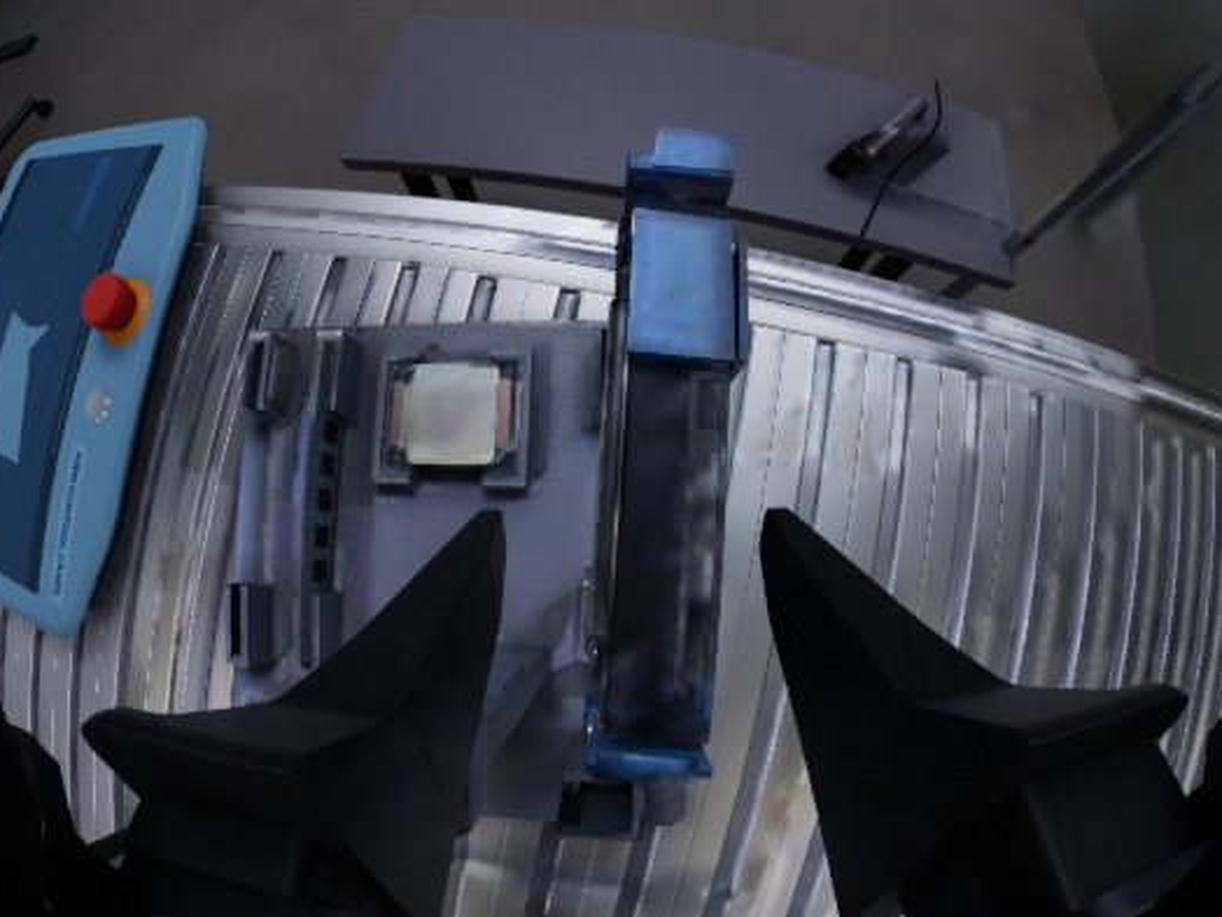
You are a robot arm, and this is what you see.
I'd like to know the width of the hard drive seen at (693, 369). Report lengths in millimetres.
Approximately 21 mm
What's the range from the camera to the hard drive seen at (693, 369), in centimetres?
Approximately 10.6 cm
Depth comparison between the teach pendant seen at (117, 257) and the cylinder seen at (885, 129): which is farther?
The cylinder
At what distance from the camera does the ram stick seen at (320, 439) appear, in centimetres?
Approximately 24.0 cm
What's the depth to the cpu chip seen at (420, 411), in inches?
Approximately 9.9 in
